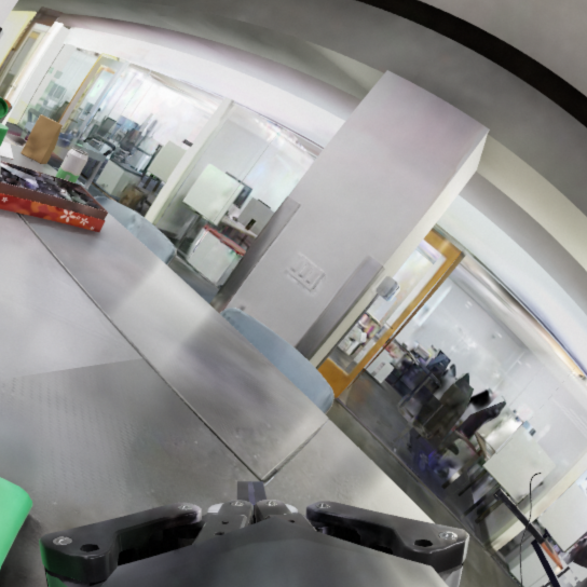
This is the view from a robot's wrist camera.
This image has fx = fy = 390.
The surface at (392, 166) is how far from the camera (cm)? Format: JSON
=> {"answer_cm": 181.2}
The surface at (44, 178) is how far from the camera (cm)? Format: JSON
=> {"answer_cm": 78.2}
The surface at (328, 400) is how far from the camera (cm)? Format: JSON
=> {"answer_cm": 119.0}
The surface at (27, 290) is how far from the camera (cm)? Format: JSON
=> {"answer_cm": 45.0}
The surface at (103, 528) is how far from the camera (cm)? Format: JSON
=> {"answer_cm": 8.7}
